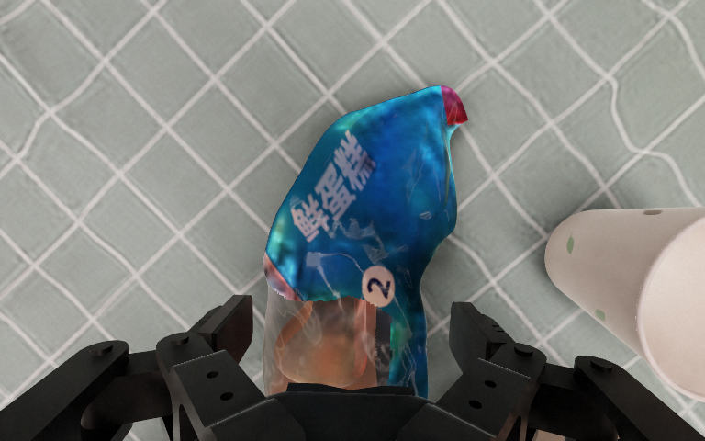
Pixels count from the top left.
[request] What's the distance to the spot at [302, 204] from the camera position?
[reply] The distance between the lens and the spot at [302, 204] is 5.7 in.
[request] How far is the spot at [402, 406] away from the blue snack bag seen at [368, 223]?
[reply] The distance of the spot at [402, 406] from the blue snack bag seen at [368, 223] is about 3.1 in.
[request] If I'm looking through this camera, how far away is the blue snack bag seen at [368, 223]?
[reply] The estimated depth of the blue snack bag seen at [368, 223] from the camera is 5.6 in.
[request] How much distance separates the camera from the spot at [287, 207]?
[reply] Measured from the camera, the spot at [287, 207] is 5.8 in away.
